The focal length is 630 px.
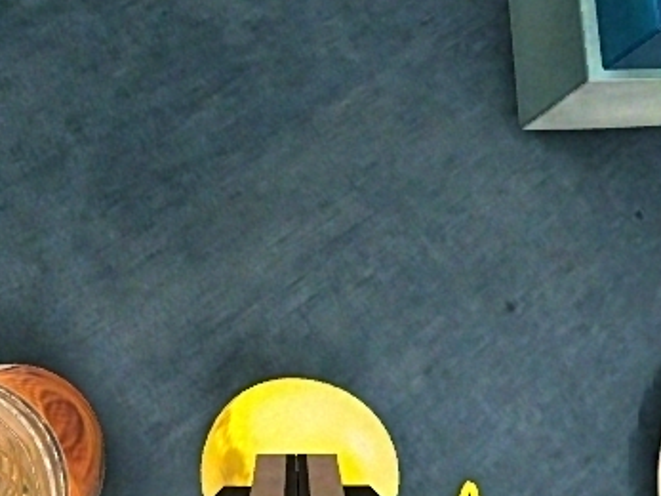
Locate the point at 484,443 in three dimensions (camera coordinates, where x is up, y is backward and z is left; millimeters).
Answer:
(-80, -278, -63)

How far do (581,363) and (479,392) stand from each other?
0.05 metres

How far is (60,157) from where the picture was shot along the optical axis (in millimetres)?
273

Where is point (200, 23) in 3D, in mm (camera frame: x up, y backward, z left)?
(105, -282, 61)

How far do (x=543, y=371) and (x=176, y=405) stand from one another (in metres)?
0.16

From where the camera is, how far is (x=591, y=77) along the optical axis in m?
0.22

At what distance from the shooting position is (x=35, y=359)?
0.875ft

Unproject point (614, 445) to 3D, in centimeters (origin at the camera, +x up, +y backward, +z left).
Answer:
(-8.1, -28.2, -11.8)

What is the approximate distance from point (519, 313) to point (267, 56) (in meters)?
0.16

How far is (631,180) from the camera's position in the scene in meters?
0.29

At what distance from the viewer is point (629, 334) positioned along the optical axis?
0.29 meters

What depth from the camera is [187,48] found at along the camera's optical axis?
0.922 ft

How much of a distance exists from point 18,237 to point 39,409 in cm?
8.4

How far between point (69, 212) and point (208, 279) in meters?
0.07

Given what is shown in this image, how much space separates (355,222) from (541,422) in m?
0.12

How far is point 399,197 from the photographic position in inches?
11.14

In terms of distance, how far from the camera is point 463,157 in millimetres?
287

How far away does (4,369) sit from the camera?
0.813ft
